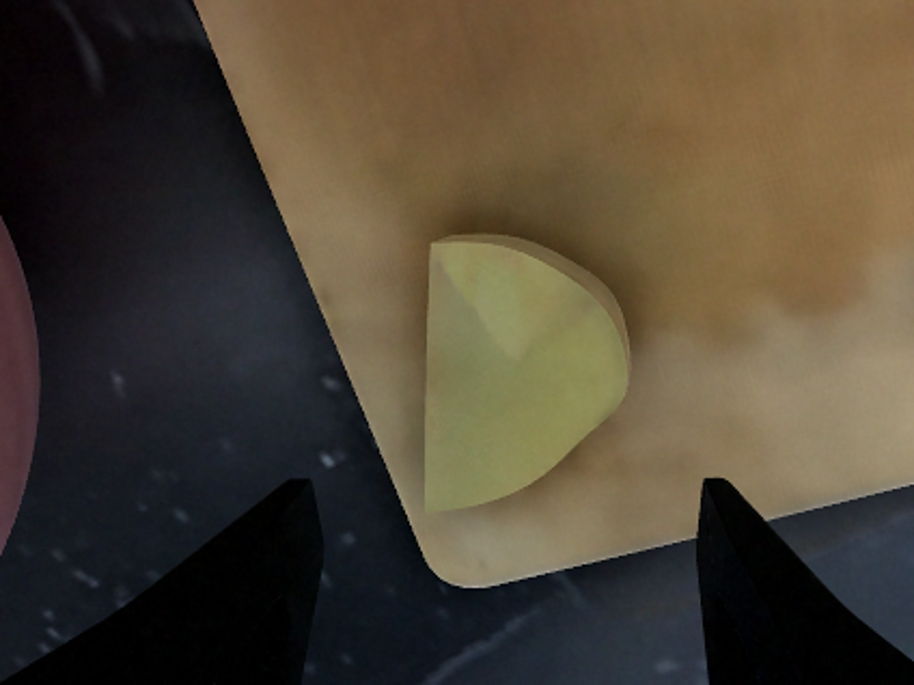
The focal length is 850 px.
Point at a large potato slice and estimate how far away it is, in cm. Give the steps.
Pixel: (511, 350)
Edge pixels: (427, 373), (629, 373)
Size in the image = 629 − 427 = 202 px
Actual size ≈ 3.7 cm
Distance = focal length × actual size ÷ size in the image = 850 × 3.7 ÷ 202 = 15.6 cm
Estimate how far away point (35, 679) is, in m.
0.068
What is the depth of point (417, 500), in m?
0.168
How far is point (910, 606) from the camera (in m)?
0.189
